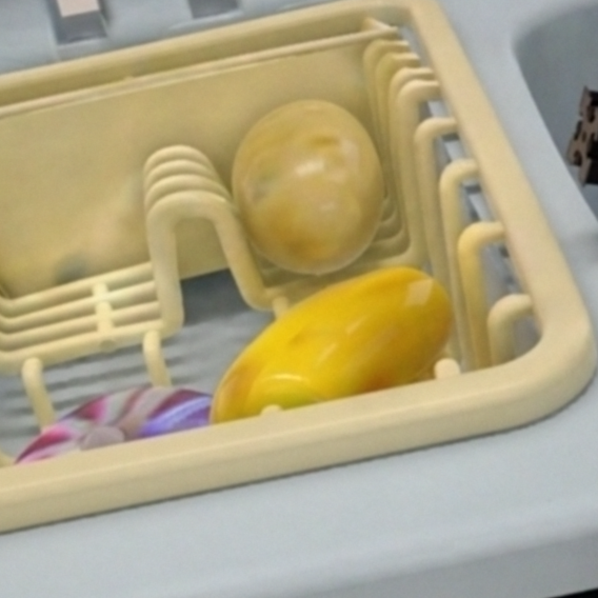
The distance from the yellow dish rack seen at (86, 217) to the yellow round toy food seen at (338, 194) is 6.3 cm.
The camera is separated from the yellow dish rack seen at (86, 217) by 34.3 cm.
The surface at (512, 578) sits 19.3 cm from the camera.
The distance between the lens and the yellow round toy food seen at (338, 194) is 30.3 cm.
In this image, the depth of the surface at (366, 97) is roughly 34.1 cm.
